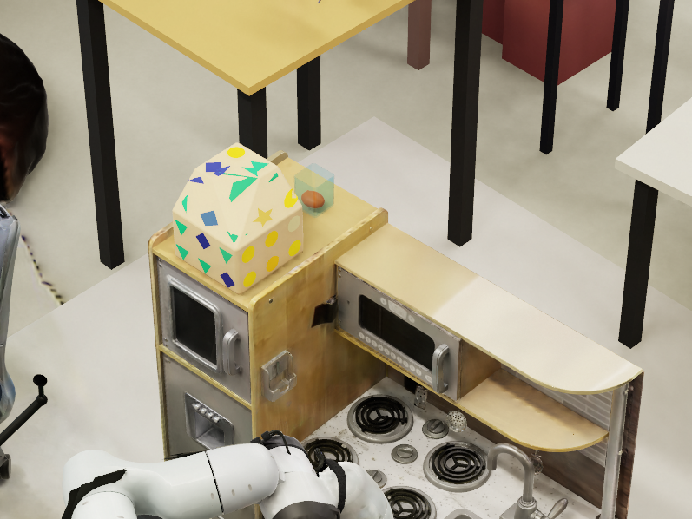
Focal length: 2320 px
Question: To pick up the colourful block, how wide is it across?
Answer: It's about 0.26 metres across.

Question: From where this photo was taken, how far away is the translucent container?
Answer: 4.51 metres.

Question: If I'm looking through this camera, how far away is the colourful block?
Answer: Its depth is about 4.32 metres.

